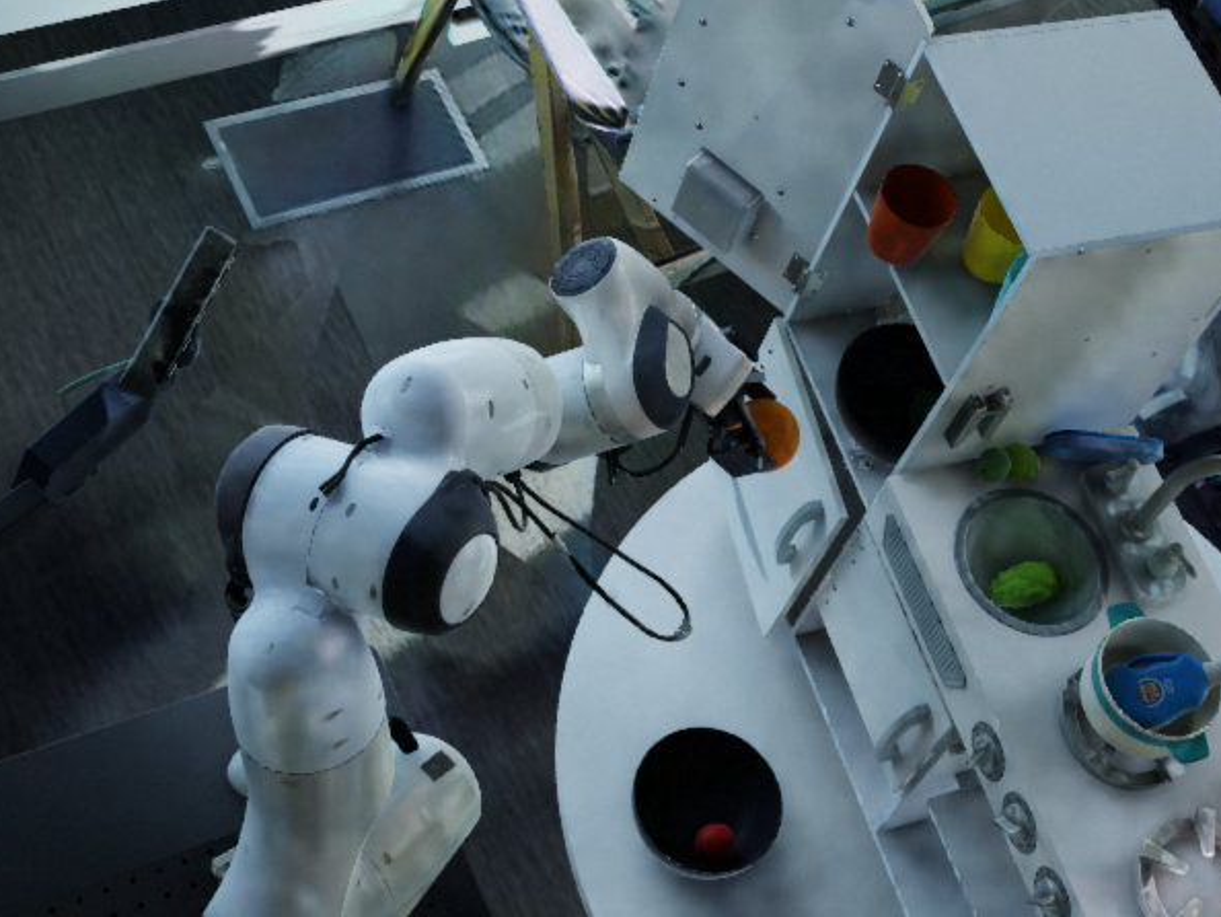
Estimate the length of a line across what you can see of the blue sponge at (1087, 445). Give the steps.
Physical span ~ 12.3 cm
Edge pixels: (1042, 441), (1163, 453)
Span in the image = sqrt((1163 - 1042)**2 + (453 - 441)**2) = 122 px
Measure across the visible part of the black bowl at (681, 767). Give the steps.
Physical span ~ 17.5 cm
Edge pixels: (707, 727), (707, 879)
Span in the image = 879 - 727 = 152 px
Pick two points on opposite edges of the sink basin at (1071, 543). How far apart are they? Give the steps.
Physical span ~ 16.6 cm
Edge pixels: (972, 503), (1091, 622)
Span in the image = sqrt((1091 - 972)**2 + (622 - 503)**2) = 168 px
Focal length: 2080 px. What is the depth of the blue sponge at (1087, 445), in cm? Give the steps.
Distance = focal length * physical span / span in the image = 2080 * 12.3 / 122 = 209.7 cm
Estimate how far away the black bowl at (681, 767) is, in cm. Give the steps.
Distance = focal length * physical span / span in the image = 2080 * 17.5 / 152 = 239.5 cm
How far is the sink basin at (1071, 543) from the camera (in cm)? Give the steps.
Distance = focal length * physical span / span in the image = 2080 * 16.6 / 168 = 205.5 cm
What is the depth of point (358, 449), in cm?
149.6
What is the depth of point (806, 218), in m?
2.188
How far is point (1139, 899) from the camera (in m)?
1.910
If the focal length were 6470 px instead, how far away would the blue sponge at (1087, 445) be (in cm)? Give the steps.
Distance = focal length * physical span / span in the image = 6470 * 12.3 / 122 = 652.3 cm
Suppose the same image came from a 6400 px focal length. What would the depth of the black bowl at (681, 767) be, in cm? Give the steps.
Distance = focal length * physical span / span in the image = 6400 * 17.5 / 152 = 736.8 cm
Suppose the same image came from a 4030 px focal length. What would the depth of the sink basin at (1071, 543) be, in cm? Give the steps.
Distance = focal length * physical span / span in the image = 4030 * 16.6 / 168 = 398.2 cm
